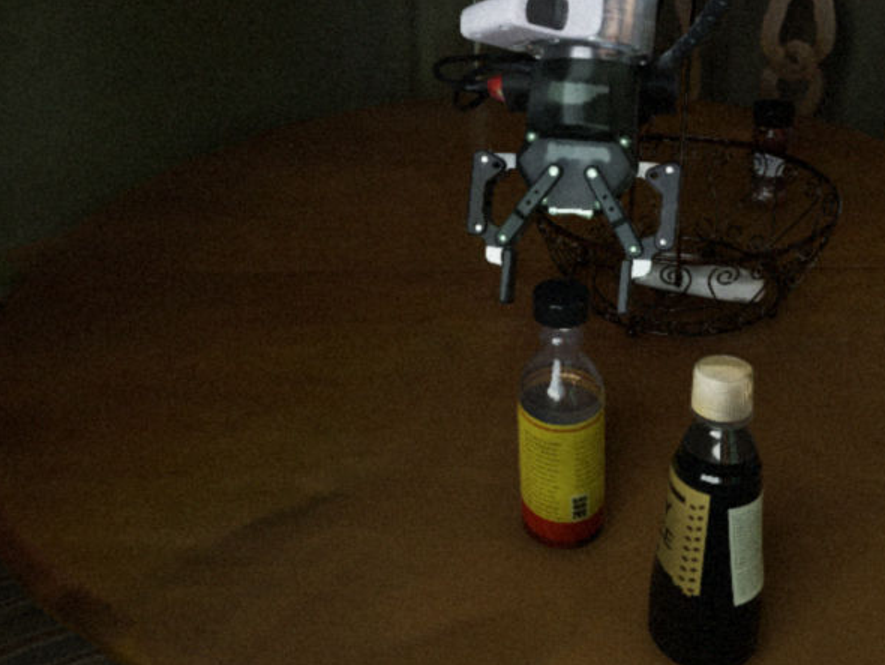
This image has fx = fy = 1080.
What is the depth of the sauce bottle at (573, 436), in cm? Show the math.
Actual span ~ 6.0 cm
Endpoints: (519, 436), (604, 436)
Span in the image = 604 - 519 = 85 px
Distance = focal length * actual span / span in the image = 1080 * 6.0 / 85 = 76.2 cm
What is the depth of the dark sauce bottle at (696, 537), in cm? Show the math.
Actual span ~ 6.1 cm
Endpoints: (658, 535), (761, 543)
Span in the image = sqrt((761 - 658)**2 + (543 - 535)**2) = 103 px
Distance = focal length * actual span / span in the image = 1080 * 6.1 / 103 = 64.0 cm
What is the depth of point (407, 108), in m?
1.665
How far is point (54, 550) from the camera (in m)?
0.819
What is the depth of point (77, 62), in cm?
142.6
